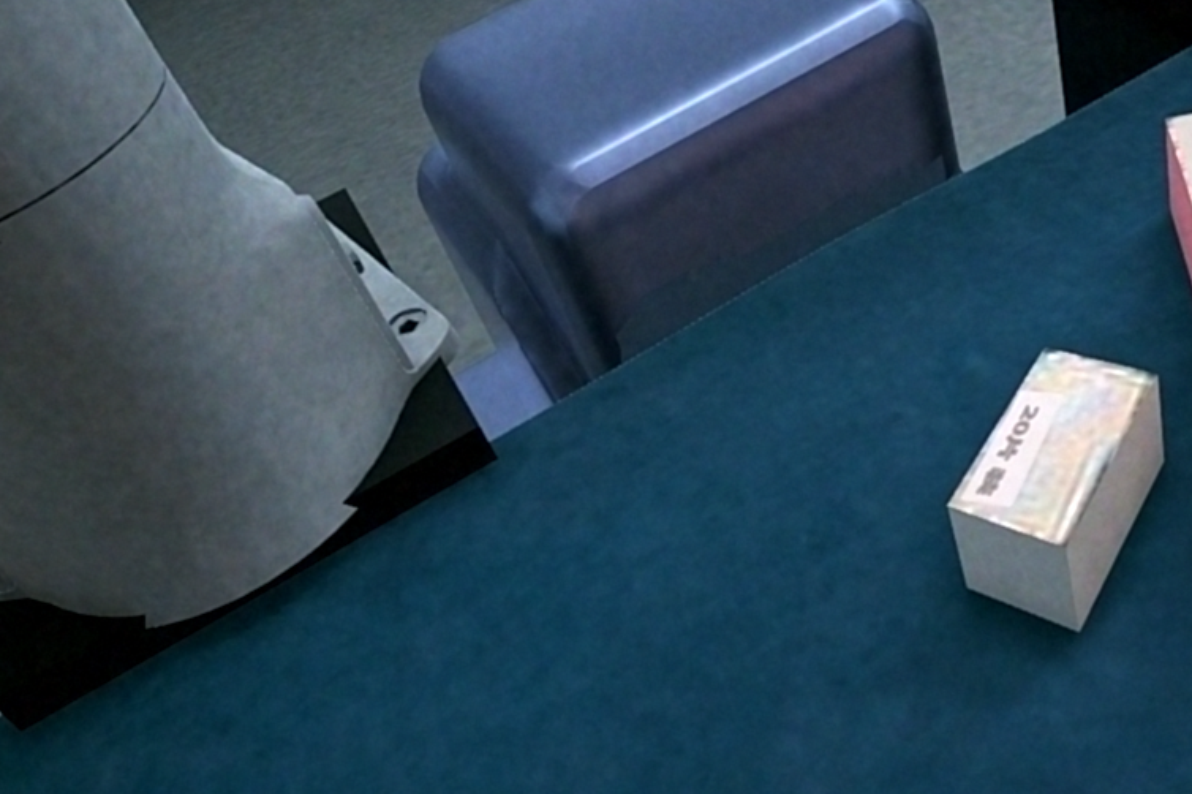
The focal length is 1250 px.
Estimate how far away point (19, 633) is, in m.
0.41
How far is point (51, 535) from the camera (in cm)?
38.7
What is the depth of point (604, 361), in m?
0.56
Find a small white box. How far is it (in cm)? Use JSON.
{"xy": [1080, 459], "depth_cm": 31.5}
